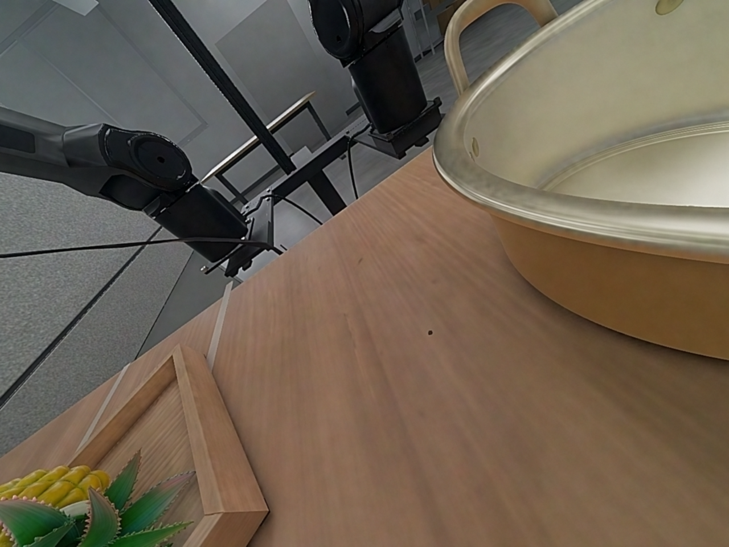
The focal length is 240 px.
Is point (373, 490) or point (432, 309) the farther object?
point (432, 309)

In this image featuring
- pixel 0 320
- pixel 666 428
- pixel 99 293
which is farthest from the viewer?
pixel 99 293

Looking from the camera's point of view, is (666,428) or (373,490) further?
(373,490)

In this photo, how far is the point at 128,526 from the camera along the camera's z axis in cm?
10.6

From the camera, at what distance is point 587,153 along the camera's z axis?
0.139m

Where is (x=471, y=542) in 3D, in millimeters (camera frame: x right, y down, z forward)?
(32, 81, 72)

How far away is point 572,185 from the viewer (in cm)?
13.2

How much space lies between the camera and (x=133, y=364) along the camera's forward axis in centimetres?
29.2

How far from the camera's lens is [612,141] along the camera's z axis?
13.4 centimetres

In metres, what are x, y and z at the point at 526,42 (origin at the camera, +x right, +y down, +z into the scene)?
(0.078, -0.111, 0.115)

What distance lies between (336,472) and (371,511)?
0.020m

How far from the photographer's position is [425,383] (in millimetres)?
107

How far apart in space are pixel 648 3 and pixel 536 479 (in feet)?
0.631

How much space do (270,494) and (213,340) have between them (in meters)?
0.161

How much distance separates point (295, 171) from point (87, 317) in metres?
0.572

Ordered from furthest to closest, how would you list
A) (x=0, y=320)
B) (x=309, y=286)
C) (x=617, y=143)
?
(x=0, y=320), (x=309, y=286), (x=617, y=143)

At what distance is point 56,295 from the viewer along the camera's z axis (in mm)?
512

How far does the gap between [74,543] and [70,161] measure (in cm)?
28.9

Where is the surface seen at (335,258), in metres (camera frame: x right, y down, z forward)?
(-0.026, -0.013, 0.212)

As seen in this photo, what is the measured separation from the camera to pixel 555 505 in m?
0.068

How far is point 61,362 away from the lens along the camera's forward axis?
45.6cm

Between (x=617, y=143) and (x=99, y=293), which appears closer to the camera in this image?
(x=617, y=143)

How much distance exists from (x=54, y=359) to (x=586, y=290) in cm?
77.1
